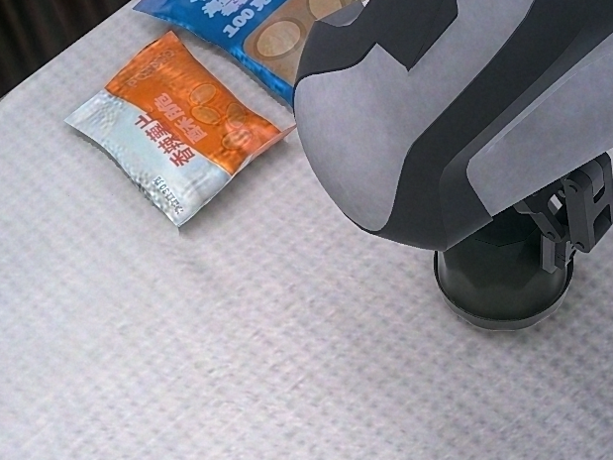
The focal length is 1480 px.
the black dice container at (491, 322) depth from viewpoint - 85.8cm
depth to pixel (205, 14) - 100.1cm
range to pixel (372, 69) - 49.9cm
